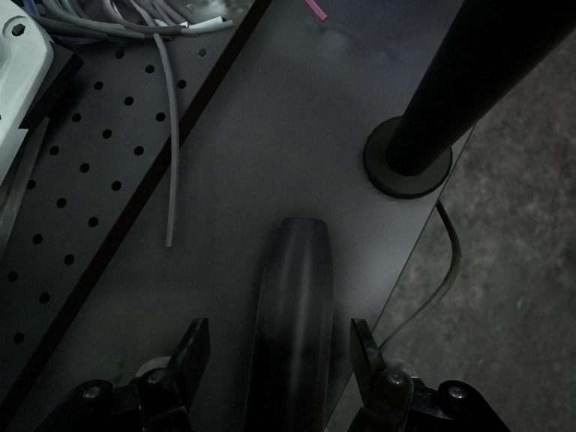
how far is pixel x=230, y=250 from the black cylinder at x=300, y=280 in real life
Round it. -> Looks like 0.06m.
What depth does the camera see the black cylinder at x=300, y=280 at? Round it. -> 0.15m.
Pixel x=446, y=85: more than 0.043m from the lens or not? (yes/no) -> Yes
